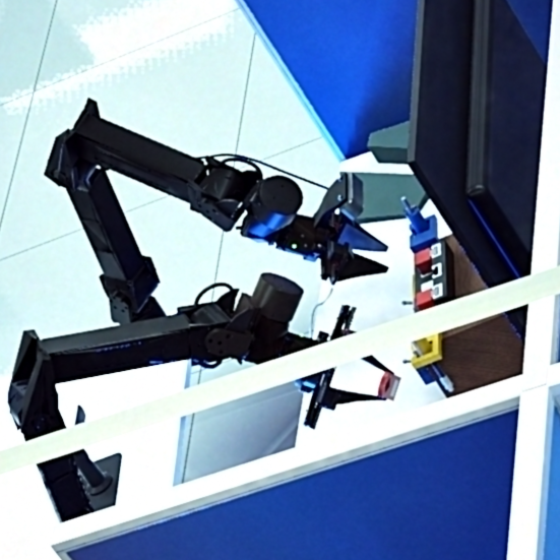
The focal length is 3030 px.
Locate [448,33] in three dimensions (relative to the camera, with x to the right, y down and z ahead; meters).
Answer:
(0.214, -0.314, 3.855)

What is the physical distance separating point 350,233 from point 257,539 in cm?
86.7

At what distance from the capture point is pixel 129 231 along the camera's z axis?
4.406 metres

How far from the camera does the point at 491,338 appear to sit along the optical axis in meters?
3.972

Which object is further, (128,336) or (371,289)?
(371,289)

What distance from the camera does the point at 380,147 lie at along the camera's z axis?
455.8 centimetres

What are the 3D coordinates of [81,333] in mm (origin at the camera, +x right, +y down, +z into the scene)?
(-254, 69, 3882)

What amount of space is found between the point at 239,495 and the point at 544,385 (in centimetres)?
38.5

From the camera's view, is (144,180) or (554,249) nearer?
(554,249)

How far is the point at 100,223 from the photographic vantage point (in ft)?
14.275

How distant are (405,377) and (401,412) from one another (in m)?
0.071

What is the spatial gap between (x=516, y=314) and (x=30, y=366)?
646 mm

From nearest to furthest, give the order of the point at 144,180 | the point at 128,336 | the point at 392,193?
the point at 128,336 < the point at 144,180 < the point at 392,193

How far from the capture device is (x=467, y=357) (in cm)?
399.2

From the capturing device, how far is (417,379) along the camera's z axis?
414.9 centimetres

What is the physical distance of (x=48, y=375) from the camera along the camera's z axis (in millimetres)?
3825

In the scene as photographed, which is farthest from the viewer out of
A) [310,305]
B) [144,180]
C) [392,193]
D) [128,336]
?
[310,305]

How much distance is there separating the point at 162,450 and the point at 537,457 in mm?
1247

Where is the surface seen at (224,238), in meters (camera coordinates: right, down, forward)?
(-0.113, -0.084, 6.121)

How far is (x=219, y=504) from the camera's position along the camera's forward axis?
341.1 centimetres

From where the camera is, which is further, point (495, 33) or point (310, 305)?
point (310, 305)

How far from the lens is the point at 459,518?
3384 millimetres

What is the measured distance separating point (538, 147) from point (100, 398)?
899 millimetres
